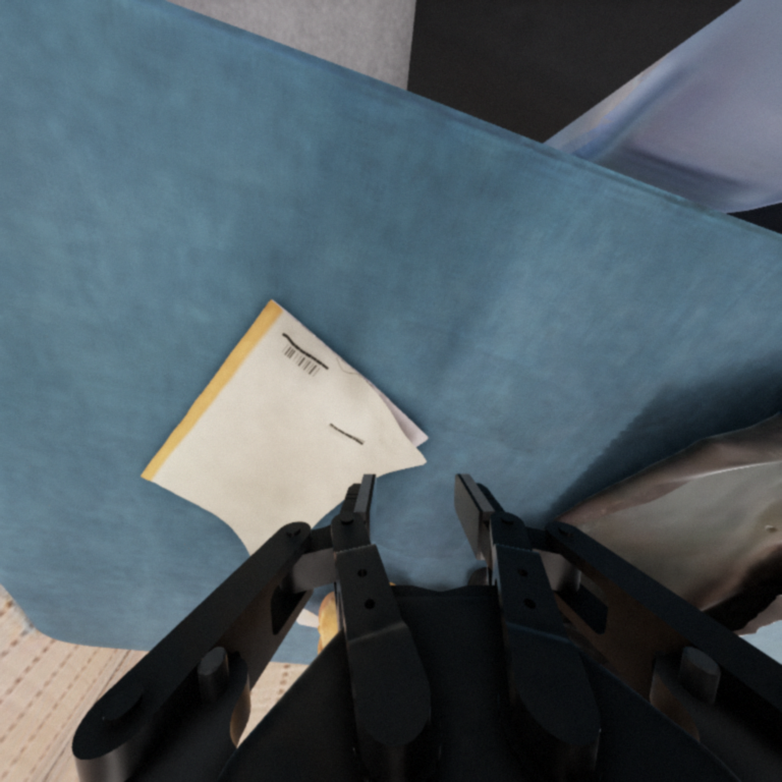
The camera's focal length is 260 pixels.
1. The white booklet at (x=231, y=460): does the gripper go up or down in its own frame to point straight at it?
Down
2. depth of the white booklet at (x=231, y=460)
21.8 cm
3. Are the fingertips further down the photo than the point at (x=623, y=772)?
No
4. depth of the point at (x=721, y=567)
30.3 cm
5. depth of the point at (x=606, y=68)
15.8 cm
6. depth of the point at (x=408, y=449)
19.0 cm
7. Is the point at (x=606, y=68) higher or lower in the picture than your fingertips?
Higher
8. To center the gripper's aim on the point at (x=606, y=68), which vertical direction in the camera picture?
Up
